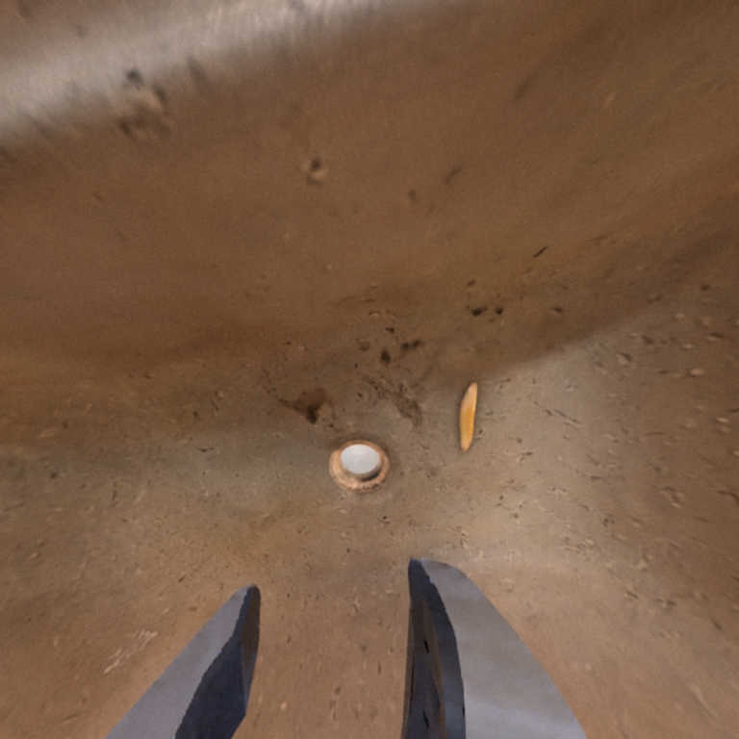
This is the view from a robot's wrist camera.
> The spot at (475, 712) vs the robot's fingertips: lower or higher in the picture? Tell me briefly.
The spot at (475, 712) is lower in the picture.
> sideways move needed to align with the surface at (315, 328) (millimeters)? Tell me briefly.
Probably 31 millimetres left.
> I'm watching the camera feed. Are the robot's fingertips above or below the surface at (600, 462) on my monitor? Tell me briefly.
In the photo, the robot's fingertips are below the surface at (600, 462).
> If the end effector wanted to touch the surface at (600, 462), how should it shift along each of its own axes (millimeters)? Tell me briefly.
Shift 205 millimetres right, 30 millimetres down and 139 millimetres forward.
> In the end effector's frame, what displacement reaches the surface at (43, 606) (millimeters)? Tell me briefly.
Shift 230 millimetres left, 123 millimetres down and 99 millimetres forward.
